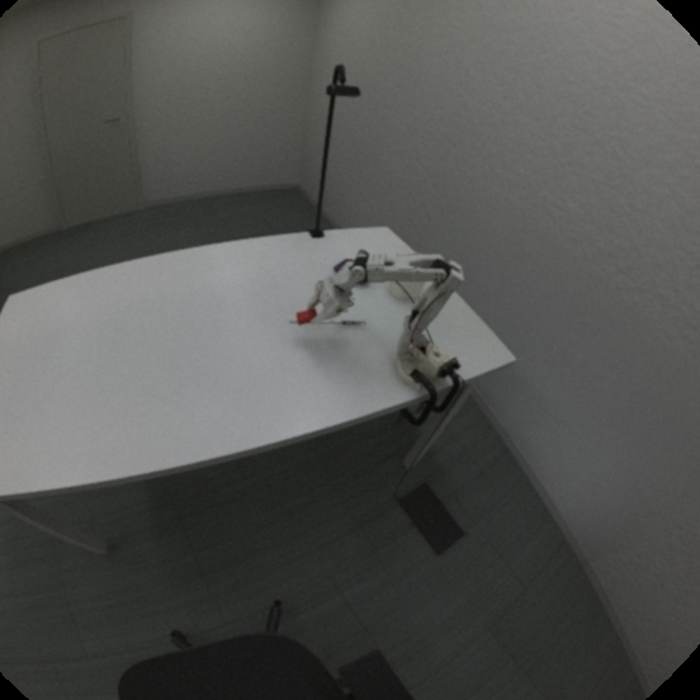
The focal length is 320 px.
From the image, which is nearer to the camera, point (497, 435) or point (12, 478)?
point (12, 478)

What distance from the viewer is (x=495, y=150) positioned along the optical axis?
3.550ft

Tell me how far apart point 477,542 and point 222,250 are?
1.417 meters

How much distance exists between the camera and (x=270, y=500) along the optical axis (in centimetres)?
110.3

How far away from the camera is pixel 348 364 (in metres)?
0.668

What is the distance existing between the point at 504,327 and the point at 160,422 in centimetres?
133.1

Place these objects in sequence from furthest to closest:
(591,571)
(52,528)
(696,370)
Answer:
(591,571)
(696,370)
(52,528)

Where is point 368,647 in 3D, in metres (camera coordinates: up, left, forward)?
(-1.004, -0.075, 0.768)

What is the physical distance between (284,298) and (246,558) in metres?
0.894

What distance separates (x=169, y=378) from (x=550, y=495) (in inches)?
60.66

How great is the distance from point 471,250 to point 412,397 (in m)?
1.040

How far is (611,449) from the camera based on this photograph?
0.893m

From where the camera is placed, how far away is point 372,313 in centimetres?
79.2

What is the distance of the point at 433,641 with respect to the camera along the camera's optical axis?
0.793 m

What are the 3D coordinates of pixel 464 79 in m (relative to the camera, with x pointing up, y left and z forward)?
(1.224, -0.539, 1.046)

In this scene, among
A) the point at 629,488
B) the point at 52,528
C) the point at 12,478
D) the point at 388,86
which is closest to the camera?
the point at 12,478

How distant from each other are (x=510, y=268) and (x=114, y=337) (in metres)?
1.392

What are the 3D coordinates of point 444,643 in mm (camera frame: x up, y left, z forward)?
(-1046, -349, 786)

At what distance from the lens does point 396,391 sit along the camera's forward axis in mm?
639

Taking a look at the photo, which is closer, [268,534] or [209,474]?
[268,534]

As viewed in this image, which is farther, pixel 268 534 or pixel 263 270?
pixel 268 534

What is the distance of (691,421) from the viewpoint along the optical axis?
0.591m

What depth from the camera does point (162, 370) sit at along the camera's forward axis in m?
0.577
